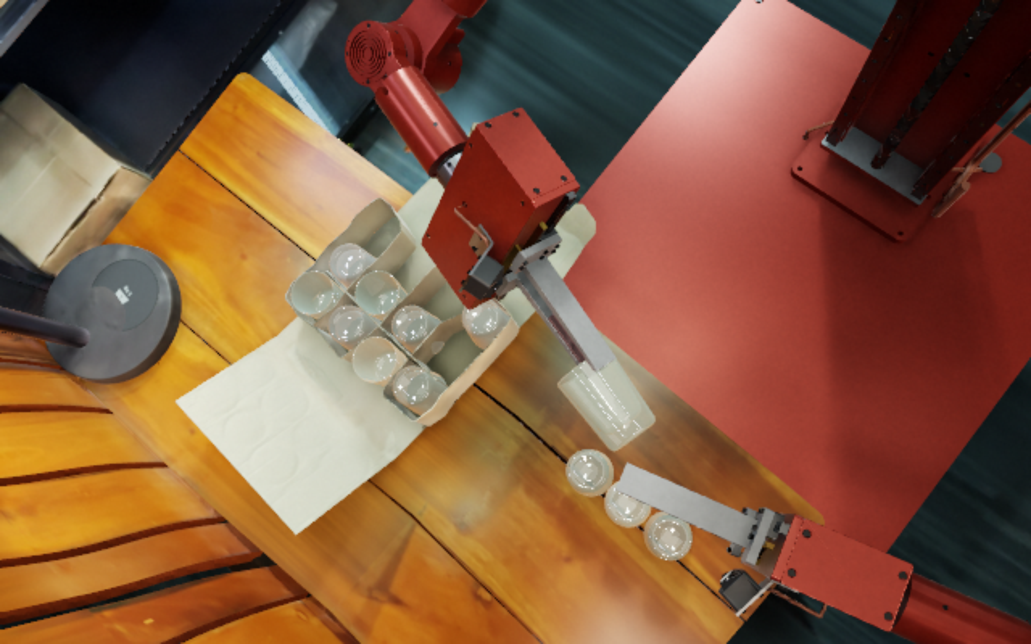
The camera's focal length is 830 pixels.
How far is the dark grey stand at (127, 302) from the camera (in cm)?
97.2
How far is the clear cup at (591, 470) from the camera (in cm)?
86.5
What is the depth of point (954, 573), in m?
1.21
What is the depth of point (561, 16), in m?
1.49
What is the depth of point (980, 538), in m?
1.21
